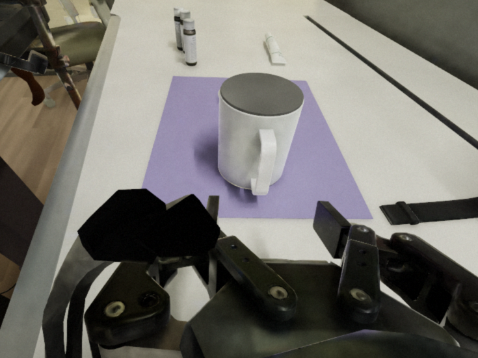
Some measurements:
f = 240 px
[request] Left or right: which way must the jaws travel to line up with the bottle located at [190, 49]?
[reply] I'd say left.
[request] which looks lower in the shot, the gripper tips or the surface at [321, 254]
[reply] In the shot, the surface at [321, 254] appears lower than the gripper tips.
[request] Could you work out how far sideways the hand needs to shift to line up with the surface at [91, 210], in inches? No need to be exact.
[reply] Estimate: 7 in left.
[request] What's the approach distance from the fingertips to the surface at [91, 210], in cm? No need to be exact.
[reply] Close to 8 cm.
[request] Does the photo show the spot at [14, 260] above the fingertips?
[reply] No.
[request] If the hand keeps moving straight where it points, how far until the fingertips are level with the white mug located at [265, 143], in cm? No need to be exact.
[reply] 5 cm.
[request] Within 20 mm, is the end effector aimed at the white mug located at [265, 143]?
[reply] no
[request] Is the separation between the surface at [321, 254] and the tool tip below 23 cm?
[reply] yes
